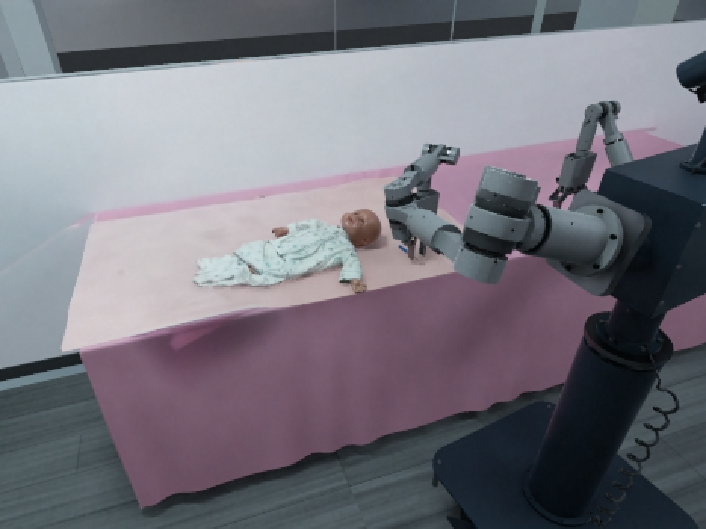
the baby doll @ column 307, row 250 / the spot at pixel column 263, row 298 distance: 0.21m.
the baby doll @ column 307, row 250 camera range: 1.41m.
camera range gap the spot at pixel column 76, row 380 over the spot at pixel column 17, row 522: 0.53m.
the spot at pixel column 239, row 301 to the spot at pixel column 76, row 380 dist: 1.24m.
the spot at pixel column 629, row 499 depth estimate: 1.37m.
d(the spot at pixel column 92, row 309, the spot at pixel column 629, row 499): 1.59m.
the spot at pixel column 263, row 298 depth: 1.30m.
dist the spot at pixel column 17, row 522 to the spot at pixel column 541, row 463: 1.67m.
